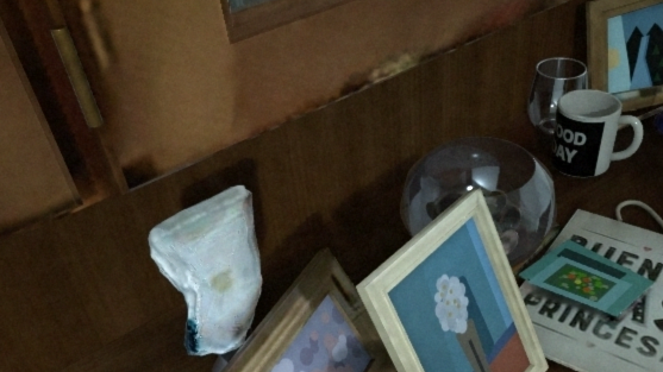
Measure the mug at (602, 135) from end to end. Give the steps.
Real size: about 10.9 cm
Endpoints: (554, 129), (641, 140)
Apparent size = sqrt((641 - 554)^2 + (140 - 129)^2) = 88 px
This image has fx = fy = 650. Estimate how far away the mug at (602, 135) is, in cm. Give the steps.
Distance = focal length * real size / apparent size = 650 * 10.9 / 88 = 80.5 cm
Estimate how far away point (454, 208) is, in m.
0.533
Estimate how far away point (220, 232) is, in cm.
49.3
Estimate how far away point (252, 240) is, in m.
0.523
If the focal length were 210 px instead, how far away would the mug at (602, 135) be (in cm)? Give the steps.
Distance = focal length * real size / apparent size = 210 * 10.9 / 88 = 26.0 cm
